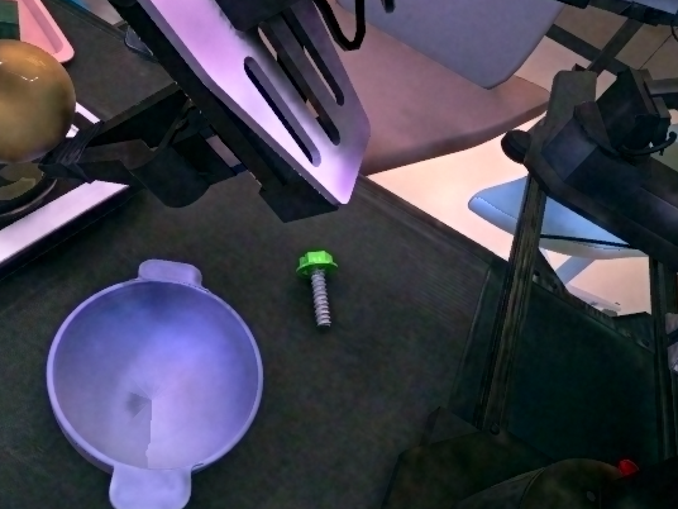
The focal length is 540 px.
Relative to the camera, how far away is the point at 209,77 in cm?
13.0

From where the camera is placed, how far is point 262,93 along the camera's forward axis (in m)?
0.177

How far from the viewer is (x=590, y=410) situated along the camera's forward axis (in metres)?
0.493

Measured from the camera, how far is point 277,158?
0.566ft

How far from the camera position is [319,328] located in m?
0.431

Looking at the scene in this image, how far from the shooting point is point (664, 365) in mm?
550

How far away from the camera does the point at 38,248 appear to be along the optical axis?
0.354 metres

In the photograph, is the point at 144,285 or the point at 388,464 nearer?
the point at 144,285

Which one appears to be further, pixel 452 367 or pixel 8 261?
pixel 452 367

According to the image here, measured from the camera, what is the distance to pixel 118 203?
40.6 cm

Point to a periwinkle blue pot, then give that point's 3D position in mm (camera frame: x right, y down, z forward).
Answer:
(153, 400), at (-119, 94, 339)

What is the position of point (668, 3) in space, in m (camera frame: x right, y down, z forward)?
(0.302, -0.232, 0.529)

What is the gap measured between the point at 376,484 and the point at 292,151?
0.940 feet

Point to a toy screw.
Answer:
(313, 263)

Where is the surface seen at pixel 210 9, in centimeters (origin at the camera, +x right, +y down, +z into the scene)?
(-3.2, -6.1, 13.3)

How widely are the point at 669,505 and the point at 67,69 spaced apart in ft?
1.837

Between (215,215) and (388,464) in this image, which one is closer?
(388,464)

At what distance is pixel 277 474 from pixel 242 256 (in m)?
0.176

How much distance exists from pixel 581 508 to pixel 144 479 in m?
0.226
